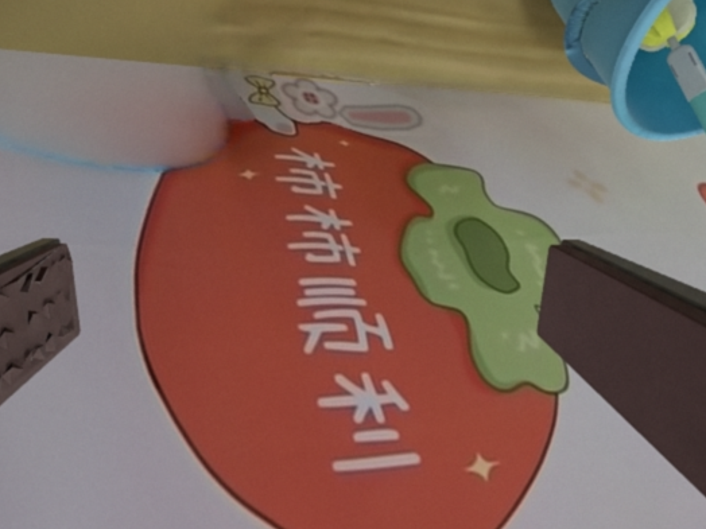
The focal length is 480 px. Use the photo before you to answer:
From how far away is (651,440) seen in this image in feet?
0.23

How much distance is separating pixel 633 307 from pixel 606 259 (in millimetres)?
15

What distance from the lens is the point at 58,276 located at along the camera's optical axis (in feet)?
0.28

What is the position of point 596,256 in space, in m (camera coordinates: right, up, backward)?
(0.042, 0.001, -0.087)

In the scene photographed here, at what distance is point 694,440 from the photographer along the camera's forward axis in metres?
0.06

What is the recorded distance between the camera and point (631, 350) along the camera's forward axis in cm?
7.3

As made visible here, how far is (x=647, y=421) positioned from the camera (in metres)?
0.07

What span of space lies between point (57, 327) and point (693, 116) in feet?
1.84

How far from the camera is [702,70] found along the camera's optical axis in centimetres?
45.5

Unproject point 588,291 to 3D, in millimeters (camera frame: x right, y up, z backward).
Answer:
(39, -5, -84)

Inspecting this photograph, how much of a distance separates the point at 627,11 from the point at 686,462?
427 mm

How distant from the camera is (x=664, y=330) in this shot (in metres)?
0.07

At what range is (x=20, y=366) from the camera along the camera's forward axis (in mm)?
75
